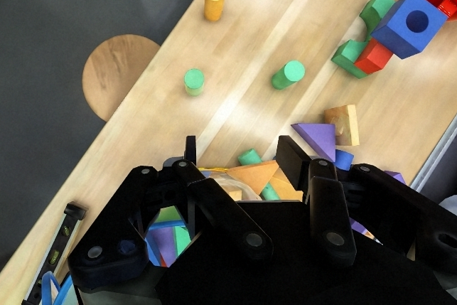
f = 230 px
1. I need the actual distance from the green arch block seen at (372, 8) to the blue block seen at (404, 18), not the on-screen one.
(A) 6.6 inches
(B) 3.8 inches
B
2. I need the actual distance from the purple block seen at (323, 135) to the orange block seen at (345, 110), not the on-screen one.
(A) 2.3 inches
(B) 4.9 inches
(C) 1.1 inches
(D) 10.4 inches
A
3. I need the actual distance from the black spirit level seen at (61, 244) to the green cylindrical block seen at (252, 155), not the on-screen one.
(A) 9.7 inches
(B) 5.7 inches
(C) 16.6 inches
C
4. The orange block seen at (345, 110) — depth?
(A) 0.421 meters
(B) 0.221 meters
A
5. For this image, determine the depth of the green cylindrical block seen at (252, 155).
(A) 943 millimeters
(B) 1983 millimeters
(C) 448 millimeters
C
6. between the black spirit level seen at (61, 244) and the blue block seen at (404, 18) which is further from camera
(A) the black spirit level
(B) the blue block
A
